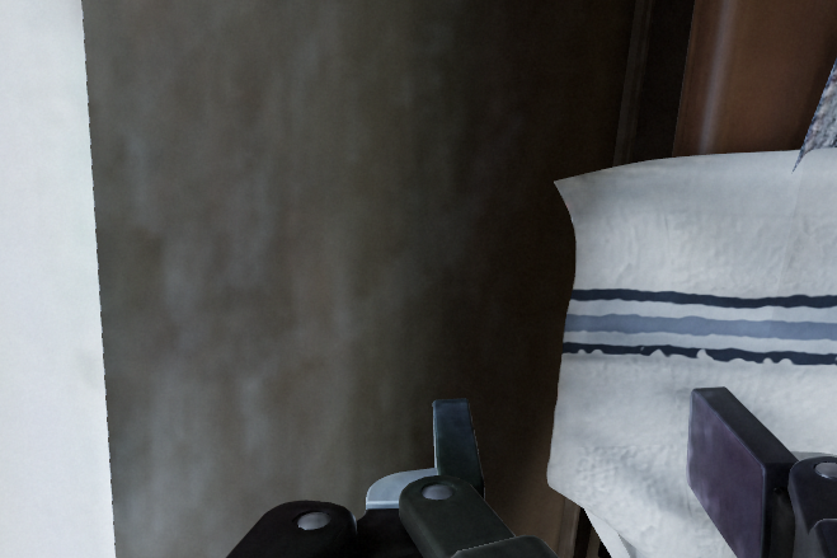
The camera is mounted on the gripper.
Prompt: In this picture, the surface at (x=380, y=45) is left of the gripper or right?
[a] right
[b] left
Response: b

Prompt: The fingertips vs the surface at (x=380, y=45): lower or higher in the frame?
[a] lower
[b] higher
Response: a

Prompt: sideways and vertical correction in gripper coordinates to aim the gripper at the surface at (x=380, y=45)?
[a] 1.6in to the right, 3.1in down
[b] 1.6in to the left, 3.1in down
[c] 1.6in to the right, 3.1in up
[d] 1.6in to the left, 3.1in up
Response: d

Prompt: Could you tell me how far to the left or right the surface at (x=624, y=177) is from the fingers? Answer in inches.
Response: 0.7in to the right

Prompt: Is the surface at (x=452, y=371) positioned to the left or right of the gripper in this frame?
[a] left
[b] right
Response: a

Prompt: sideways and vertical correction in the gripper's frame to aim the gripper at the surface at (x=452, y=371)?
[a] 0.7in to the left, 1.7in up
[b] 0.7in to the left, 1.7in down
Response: b

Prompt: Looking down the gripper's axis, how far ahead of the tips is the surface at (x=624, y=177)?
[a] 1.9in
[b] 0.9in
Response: a

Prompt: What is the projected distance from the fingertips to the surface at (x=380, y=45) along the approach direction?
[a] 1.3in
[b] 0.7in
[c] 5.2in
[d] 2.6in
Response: d

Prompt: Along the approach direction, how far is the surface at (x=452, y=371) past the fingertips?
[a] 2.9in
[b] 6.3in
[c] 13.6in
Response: b

